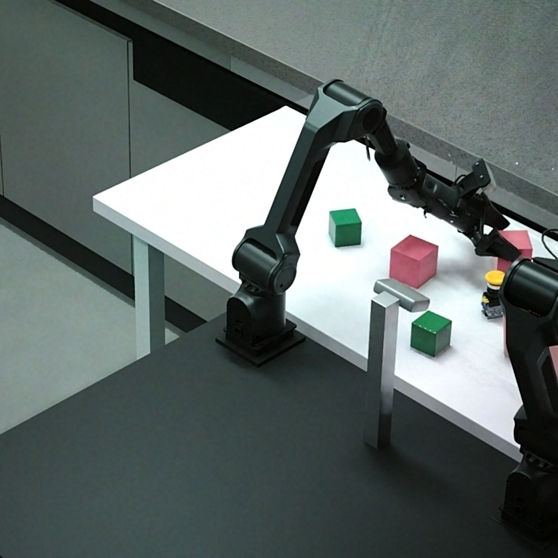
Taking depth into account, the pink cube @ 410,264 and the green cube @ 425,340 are 0.6 feet apart.
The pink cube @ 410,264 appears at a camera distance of 10.7 feet.
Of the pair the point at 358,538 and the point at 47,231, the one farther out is the point at 47,231.
